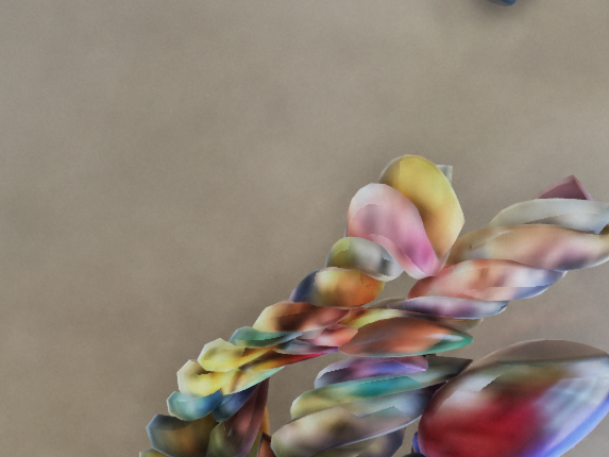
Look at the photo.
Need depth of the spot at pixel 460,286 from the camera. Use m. 0.08
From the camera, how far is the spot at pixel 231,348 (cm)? 10
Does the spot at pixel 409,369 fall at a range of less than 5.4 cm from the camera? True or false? False
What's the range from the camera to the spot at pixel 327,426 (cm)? 9
